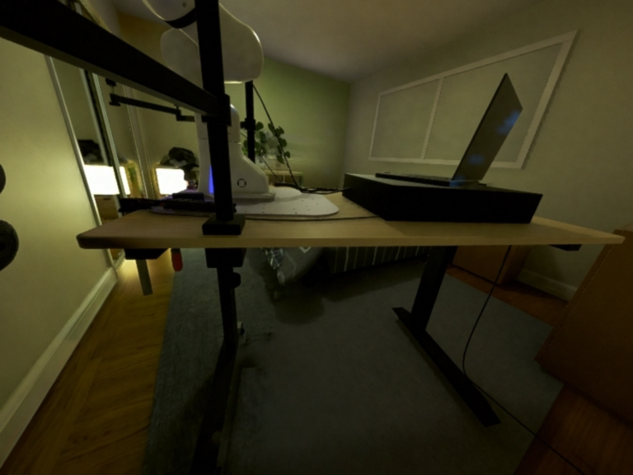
Estimate depth: the laptop at pixel (484, 143).
(A) 1.081 m
(B) 2.110 m
(C) 0.553 m
(C)
From the camera's point of view, is pixel (7, 33) or pixel (90, 169) farther away?
(A) pixel (90, 169)
(B) pixel (7, 33)
(A)
From where this photo was taken, how far away is pixel (157, 251)?
(A) 0.359 m
(B) 1.567 m
(C) 0.750 m
(A)
Depth-wise, pixel (410, 195) or pixel (49, 259): which comes first?
(A) pixel (410, 195)
(B) pixel (49, 259)
(A)
Are the camera and pixel (401, 195) separated by more than 0.2 m?
(A) Yes
(B) No
(A)
Pixel (410, 195) from the laptop at pixel (484, 143), distance?
(A) 0.277 m
(B) 0.475 m
(A)
What's the z-distance of pixel (225, 131) from the camera?
(A) 0.884 m
(B) 0.314 m
(C) 1.484 m
(D) 0.527 m
(B)
